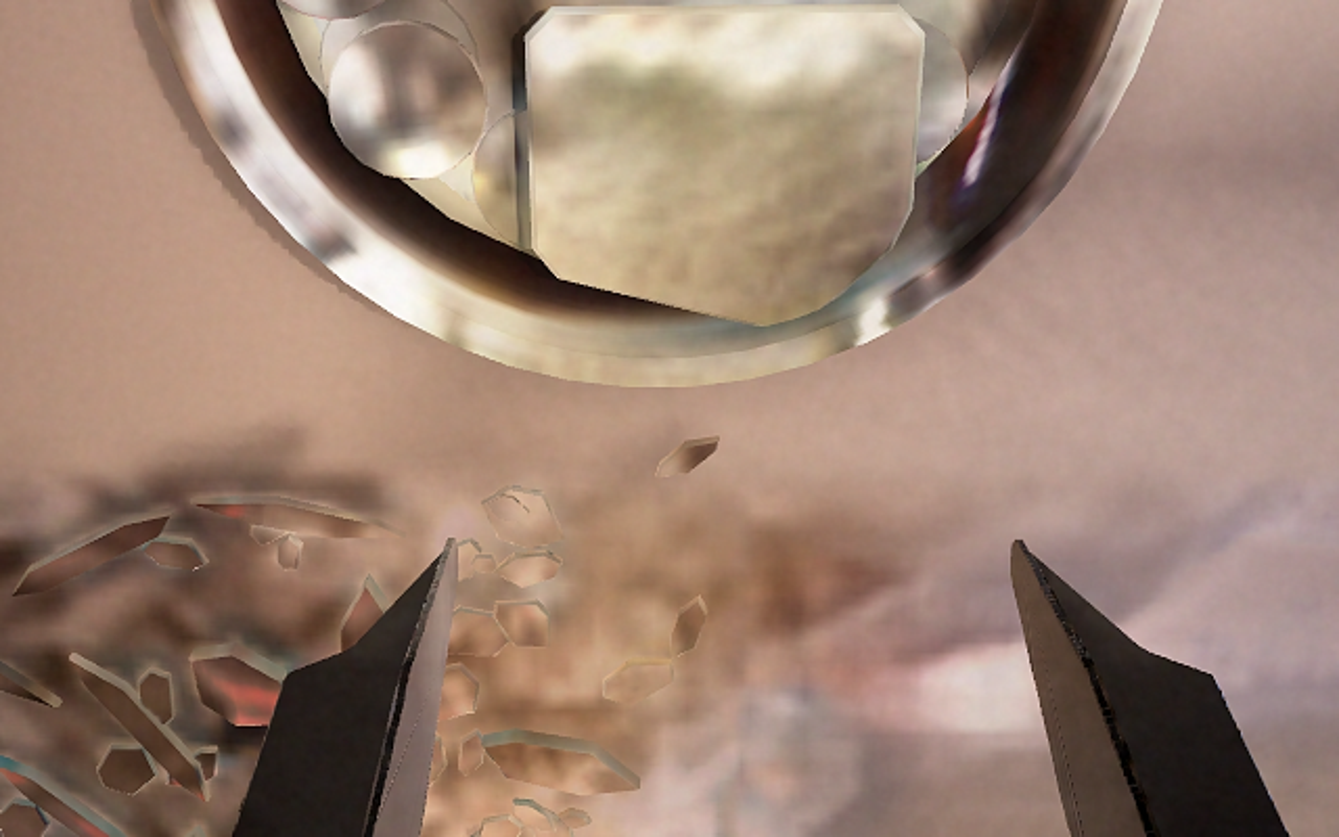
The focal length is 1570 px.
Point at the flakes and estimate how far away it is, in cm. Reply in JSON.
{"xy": [180, 758], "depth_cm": 31.5}
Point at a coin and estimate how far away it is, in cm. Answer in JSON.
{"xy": [421, 101], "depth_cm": 24.3}
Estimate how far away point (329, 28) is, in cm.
24.1
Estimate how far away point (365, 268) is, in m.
0.243
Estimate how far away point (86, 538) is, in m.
0.296
